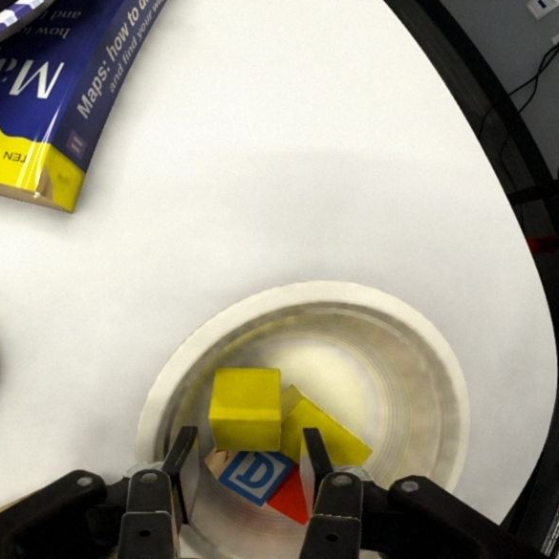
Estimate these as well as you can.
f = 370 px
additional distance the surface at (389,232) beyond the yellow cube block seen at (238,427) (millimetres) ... 77
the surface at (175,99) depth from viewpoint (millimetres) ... 197
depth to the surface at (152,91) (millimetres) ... 194
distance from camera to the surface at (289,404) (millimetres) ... 175
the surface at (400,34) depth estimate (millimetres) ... 229
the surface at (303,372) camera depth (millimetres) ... 197
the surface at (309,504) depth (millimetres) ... 107
